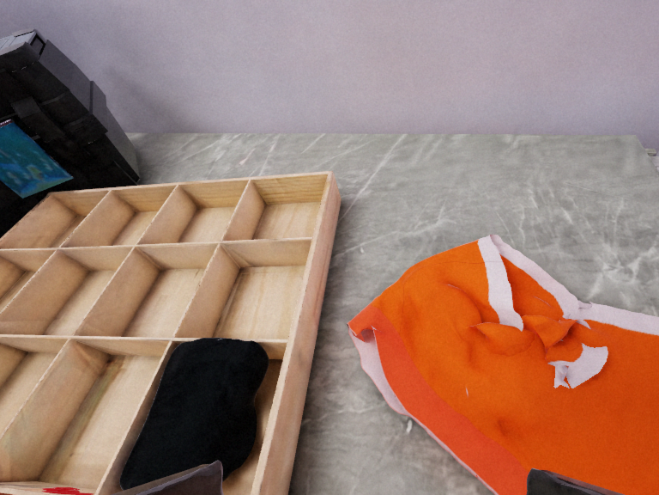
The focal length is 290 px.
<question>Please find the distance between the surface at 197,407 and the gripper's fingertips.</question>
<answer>0.208 meters, roughly.</answer>
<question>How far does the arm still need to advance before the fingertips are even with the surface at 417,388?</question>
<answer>Around 0.141 meters to go.</answer>
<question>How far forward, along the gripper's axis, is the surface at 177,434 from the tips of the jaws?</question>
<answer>Roughly 0.112 meters ahead of the tips.</answer>
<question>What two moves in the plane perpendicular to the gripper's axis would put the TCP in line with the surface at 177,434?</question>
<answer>You'd move 0.140 meters left and 0.112 meters down.</answer>
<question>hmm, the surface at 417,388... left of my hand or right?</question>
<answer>Hmm, right.</answer>
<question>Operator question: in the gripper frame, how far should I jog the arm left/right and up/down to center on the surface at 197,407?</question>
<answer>Go 0.131 meters left and 0.102 meters down.</answer>
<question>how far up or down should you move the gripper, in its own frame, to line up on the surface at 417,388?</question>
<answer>Shift 0.097 meters down.</answer>
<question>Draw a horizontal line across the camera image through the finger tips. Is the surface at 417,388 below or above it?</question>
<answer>The surface at 417,388 appears above the finger tips in the camera image.</answer>
